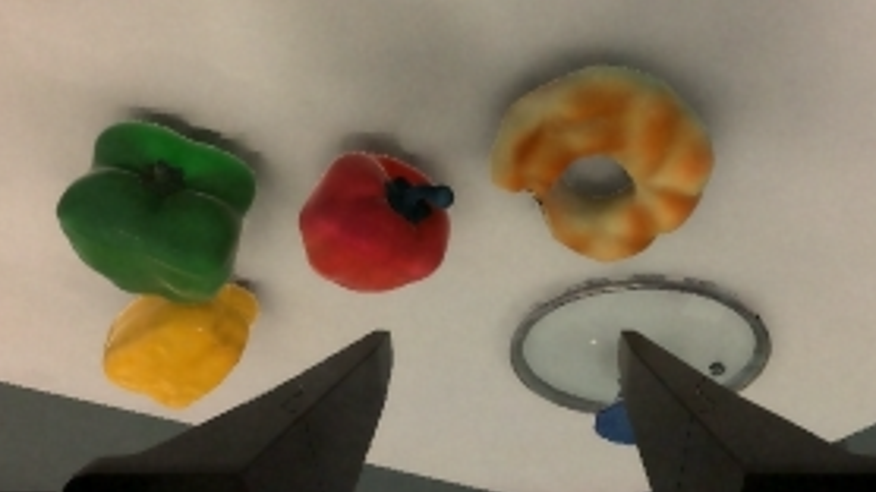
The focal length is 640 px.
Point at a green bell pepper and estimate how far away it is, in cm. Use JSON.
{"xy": [184, 238], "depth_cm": 26.5}
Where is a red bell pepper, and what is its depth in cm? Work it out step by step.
Location: (360, 209)
Edge pixels: (308, 193), (444, 260)
Size in the image = √((444 − 308)² + (260 − 193)²) = 152 px
Physical size ≈ 6.6 cm
Depth = focal length × physical size / size in the image = 640 × 6.6 / 152 = 27.8 cm
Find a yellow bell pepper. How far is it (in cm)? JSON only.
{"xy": [193, 351], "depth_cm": 36.6}
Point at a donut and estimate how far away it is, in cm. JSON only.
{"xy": [606, 99], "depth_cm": 25.4}
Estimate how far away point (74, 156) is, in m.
0.322
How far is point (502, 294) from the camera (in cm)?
39.4
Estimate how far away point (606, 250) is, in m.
0.317
